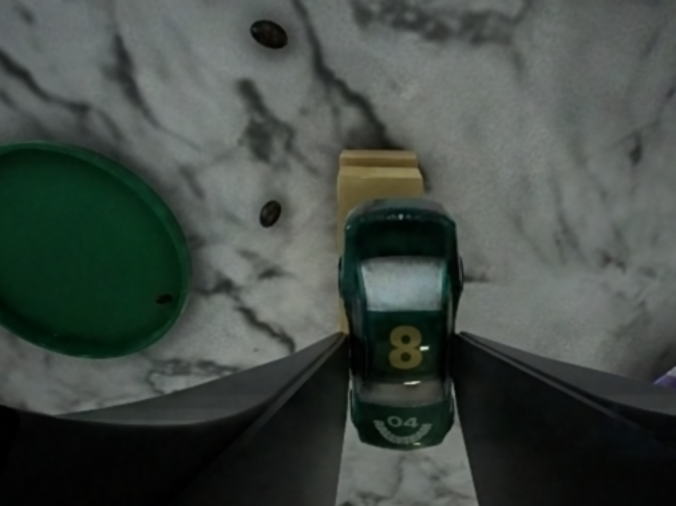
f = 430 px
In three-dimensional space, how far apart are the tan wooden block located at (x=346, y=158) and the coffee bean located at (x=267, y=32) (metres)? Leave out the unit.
0.044
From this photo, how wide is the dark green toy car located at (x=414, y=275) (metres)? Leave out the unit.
0.024
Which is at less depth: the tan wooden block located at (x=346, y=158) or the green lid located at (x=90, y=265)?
tan wooden block
